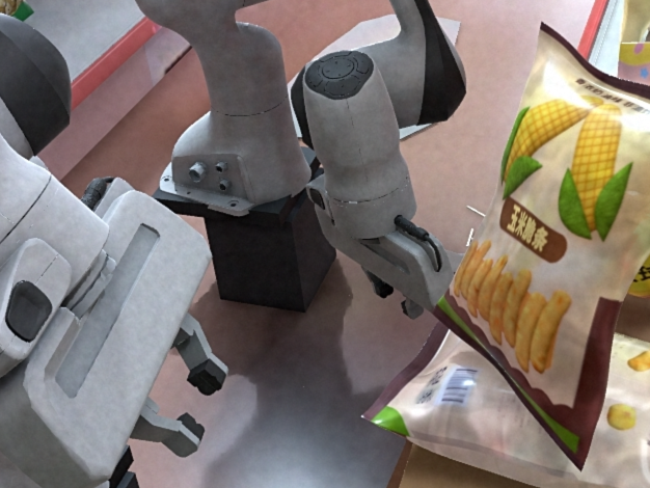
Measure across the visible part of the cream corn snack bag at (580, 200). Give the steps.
Physical size: about 21.7 cm
Endpoints: (504, 377), (633, 81)
Size in pixels = sqrt((633 - 504)^2 + (377 - 81)^2) = 323 px
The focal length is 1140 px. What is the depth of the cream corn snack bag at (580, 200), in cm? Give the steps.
Distance from the camera = focal length * physical size / size in pixels = 1140 * 21.7 / 323 = 76.6 cm
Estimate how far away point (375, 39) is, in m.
2.399
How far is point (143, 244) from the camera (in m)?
0.702
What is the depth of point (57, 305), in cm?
60.2
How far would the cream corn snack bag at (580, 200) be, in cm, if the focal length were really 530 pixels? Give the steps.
Distance from the camera = focal length * physical size / size in pixels = 530 * 21.7 / 323 = 35.6 cm
